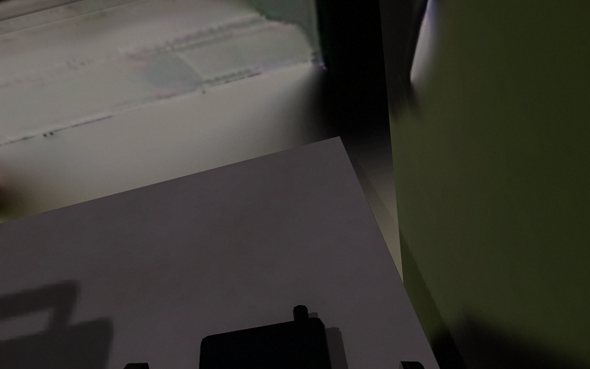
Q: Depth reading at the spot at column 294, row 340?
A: 23.1 centimetres
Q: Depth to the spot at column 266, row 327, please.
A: 24.0 centimetres
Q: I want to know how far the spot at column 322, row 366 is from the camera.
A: 21.9 centimetres
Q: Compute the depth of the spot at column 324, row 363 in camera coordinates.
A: 22.0 centimetres
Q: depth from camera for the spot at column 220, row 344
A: 23.6 centimetres
